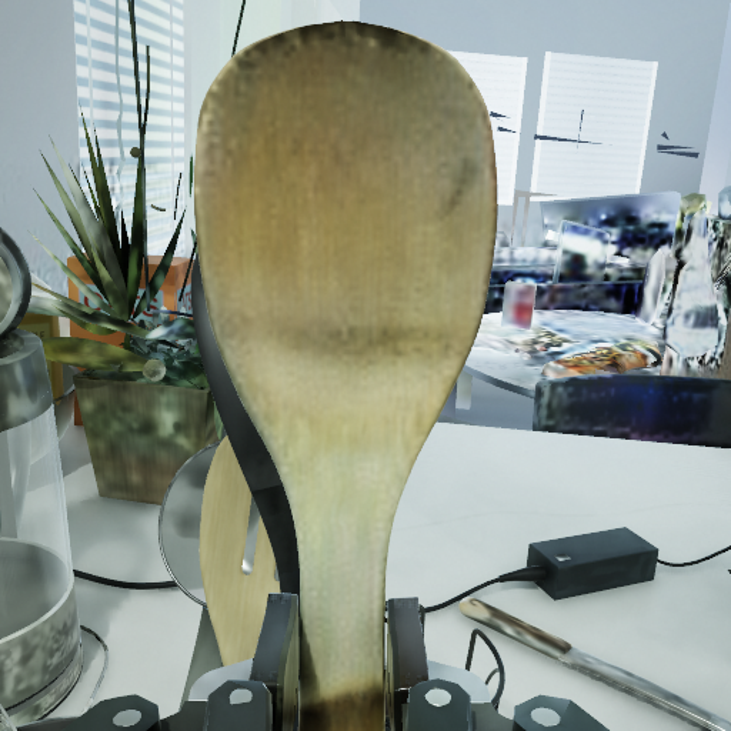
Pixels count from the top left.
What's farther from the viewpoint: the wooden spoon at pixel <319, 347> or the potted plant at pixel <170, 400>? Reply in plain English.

The more distant is the potted plant.

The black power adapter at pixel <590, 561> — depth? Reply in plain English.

The camera is 28 inches from the black power adapter at pixel <590, 561>.

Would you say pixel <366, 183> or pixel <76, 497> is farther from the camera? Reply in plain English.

That's pixel <76, 497>.

